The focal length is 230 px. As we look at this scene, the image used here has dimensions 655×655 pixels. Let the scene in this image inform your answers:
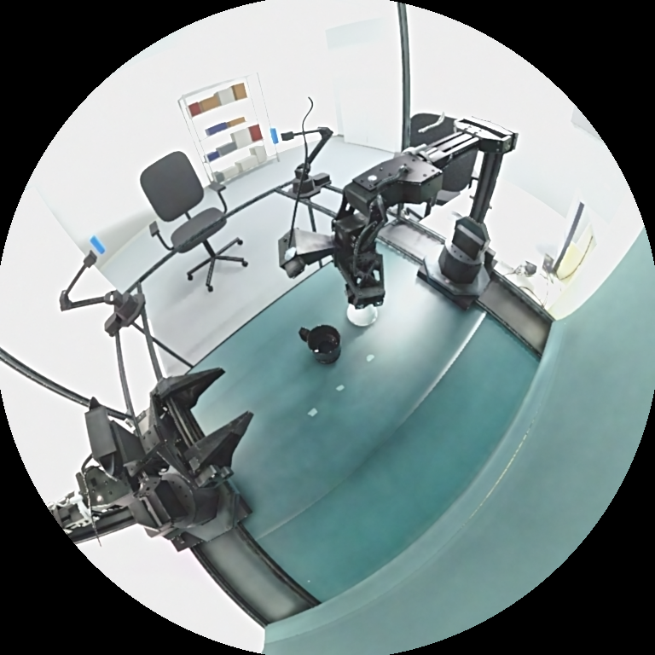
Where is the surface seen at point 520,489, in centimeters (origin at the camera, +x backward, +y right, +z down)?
(-21.8, 32.7, 27.5)

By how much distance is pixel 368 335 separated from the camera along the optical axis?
571mm

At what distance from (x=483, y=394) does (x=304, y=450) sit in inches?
17.35

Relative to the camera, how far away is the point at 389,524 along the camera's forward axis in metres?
0.340

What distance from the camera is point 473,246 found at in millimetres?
486

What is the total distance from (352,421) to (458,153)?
1.773ft

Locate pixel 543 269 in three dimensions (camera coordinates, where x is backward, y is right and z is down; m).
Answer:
(-0.628, 0.895, -0.242)

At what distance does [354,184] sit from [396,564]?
654 mm

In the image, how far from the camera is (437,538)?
0.271 m

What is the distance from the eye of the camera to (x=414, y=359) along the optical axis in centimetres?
52.4

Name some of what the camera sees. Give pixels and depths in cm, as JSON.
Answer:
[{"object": "dark handled container", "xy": [333, 334], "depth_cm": 54.6}]

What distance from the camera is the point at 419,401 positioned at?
0.471 metres

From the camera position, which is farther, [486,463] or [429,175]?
[486,463]

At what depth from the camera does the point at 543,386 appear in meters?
0.371

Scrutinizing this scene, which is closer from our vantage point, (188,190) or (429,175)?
(429,175)

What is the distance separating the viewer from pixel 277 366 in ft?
1.822

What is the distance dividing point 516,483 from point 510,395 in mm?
254
